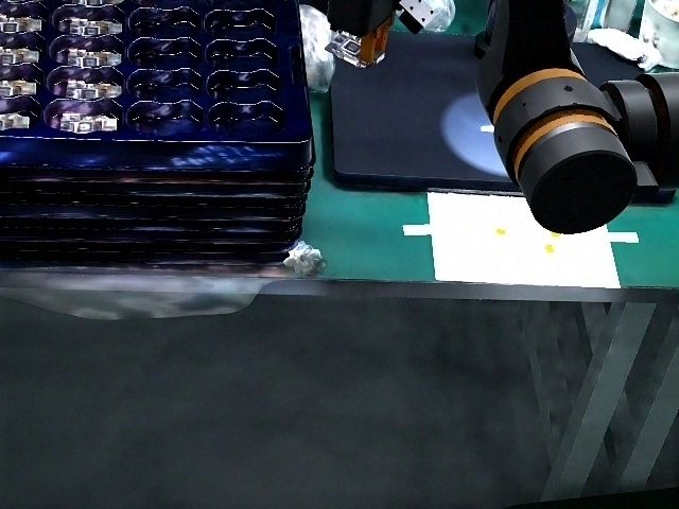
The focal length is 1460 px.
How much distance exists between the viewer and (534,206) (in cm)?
110.5

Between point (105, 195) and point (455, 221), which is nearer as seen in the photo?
point (105, 195)

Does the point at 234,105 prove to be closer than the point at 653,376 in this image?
Yes

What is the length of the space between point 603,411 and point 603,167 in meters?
0.962

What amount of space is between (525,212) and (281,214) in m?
0.310

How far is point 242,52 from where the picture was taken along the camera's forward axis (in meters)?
1.560

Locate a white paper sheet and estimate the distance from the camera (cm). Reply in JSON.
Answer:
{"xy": [519, 255], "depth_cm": 161.1}

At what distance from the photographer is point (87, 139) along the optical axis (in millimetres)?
1416

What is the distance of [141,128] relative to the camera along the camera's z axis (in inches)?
57.58

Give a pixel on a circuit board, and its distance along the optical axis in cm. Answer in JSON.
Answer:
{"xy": [350, 50], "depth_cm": 148.3}

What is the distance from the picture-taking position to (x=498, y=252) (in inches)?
63.37

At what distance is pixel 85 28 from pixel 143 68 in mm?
103

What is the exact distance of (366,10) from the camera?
135.8cm

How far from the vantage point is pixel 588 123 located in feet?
3.623

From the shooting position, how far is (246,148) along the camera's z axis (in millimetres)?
1440

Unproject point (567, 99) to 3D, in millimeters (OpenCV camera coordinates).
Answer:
(174, -119, 1117)

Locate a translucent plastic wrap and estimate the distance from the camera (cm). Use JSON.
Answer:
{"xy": [229, 294], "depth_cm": 153.2}

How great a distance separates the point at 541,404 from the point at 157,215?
923 mm

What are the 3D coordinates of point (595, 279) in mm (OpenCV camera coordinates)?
(280, 27, 1598)
